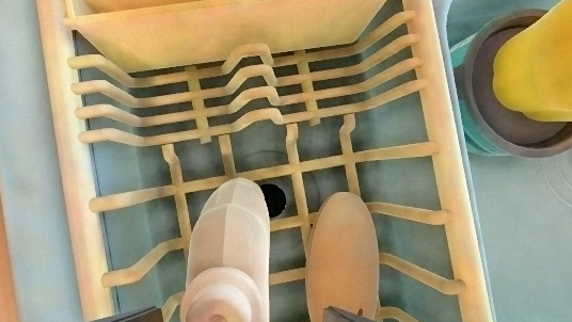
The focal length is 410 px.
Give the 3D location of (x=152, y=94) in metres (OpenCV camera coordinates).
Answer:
(-0.063, -0.031, 0.188)

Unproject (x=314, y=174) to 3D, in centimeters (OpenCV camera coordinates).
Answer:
(1.4, 0.6, 19.7)

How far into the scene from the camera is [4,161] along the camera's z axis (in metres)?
0.13

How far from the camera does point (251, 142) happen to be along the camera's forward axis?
193 mm

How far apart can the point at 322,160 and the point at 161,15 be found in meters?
0.09

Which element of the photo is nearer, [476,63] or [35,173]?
[35,173]

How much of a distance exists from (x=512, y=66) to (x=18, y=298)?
0.20 metres

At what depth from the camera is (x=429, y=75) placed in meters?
0.14

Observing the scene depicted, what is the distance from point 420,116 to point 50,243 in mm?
139

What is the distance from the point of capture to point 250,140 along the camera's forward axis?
0.634 feet

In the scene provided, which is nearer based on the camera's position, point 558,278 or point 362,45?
point 362,45

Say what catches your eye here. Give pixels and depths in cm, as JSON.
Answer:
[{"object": "cleaning liquid bottle", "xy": [236, 282], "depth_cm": 9.5}, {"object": "yellow dish rack", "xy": [289, 9], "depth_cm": 14.3}]

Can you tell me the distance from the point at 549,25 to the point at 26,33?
0.18 meters

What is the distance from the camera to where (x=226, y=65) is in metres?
0.16

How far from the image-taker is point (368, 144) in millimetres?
200

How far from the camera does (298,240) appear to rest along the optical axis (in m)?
0.20

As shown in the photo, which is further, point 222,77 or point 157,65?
point 222,77

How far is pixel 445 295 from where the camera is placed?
16.3 cm
